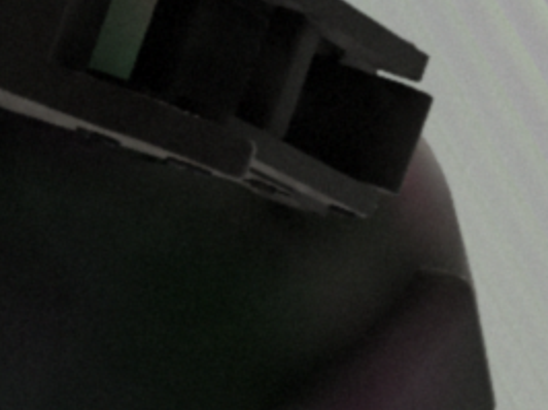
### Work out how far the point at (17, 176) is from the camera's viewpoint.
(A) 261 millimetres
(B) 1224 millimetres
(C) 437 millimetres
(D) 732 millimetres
C

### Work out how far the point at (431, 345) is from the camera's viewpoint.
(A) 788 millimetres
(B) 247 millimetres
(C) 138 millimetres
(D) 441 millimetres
D

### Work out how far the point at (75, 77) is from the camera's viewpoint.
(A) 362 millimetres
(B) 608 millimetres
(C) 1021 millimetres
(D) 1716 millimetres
A

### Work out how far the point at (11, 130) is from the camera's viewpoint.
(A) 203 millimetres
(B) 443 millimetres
B

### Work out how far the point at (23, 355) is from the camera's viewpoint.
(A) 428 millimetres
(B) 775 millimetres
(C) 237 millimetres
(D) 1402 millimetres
A

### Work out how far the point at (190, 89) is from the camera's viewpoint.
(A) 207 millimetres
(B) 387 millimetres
B

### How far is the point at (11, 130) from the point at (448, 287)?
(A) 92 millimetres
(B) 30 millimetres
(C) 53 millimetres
C

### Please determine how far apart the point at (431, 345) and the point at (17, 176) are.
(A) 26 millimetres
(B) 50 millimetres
B

